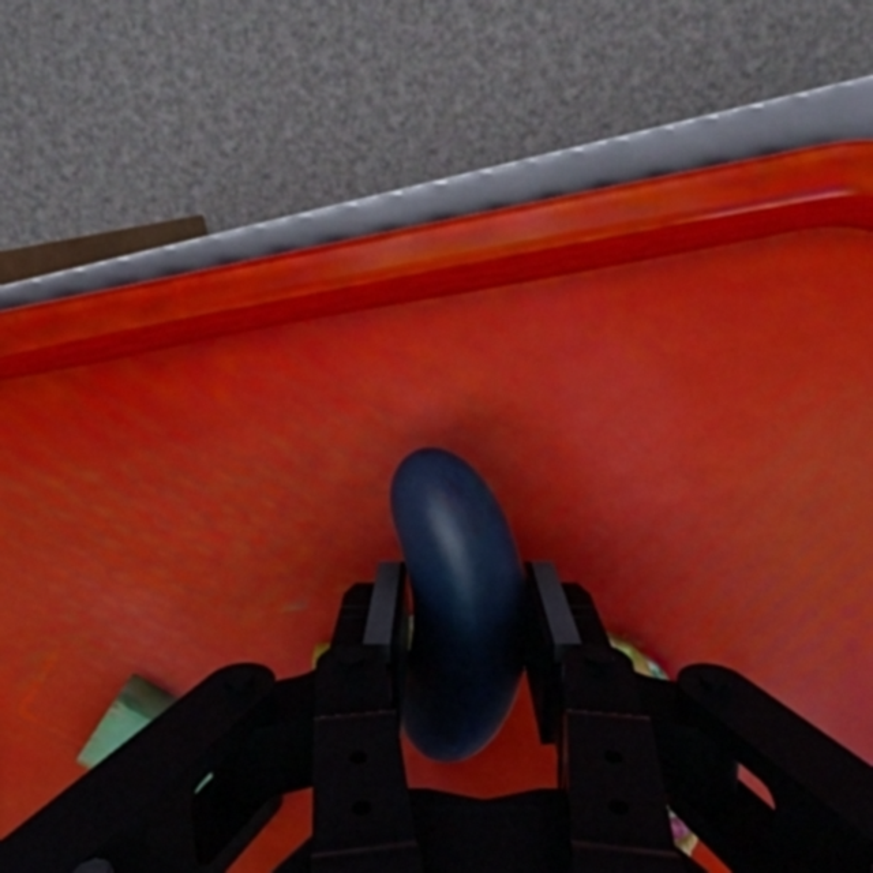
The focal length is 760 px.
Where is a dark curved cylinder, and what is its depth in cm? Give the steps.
Pixel: (484, 602)
Edge pixels: (452, 451), (470, 756)
Size in pixels = √((470 − 452)² + (756 − 451)²) = 306 px
Real size ≈ 6.8 cm
Distance = focal length × real size ÷ size in pixels = 760 × 6.8 ÷ 306 = 16.9 cm
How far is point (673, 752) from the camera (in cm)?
12.6
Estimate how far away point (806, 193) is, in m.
0.170
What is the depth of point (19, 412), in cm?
21.5
